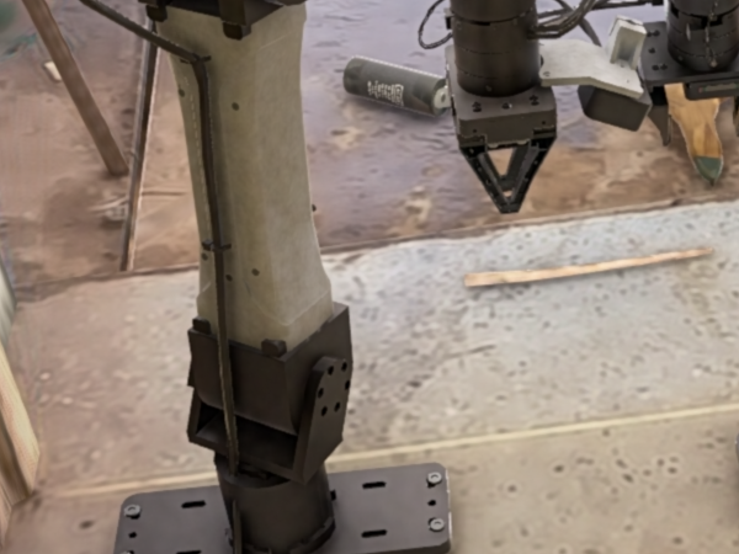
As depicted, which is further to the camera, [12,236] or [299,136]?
[12,236]

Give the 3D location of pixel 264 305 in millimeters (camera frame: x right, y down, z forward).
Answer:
(-56, 15, 851)

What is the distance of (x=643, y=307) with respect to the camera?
1109 mm

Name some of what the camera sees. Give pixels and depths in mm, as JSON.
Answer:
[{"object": "thin wooden stick", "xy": [499, 278], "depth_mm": 1145}, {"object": "dark grey cylinder", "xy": [397, 92], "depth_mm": 1352}]

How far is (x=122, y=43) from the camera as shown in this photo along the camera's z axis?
1.53 m

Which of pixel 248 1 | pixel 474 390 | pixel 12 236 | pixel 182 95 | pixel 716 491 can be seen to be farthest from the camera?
pixel 12 236

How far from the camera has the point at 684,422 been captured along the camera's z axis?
1011 mm

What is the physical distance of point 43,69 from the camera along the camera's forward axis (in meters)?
1.50

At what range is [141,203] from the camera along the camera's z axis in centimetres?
130.6

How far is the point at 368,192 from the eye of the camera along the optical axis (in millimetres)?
1279

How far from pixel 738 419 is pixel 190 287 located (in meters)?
0.42

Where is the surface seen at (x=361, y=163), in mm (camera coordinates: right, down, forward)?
(-6, -94, 1314)

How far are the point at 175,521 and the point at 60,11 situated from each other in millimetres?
769

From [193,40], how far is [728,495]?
43.1 centimetres

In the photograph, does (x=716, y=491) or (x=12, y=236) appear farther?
(x=12, y=236)

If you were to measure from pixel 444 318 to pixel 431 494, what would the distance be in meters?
0.20

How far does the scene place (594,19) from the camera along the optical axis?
57.51 inches

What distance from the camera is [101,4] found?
76.1 cm
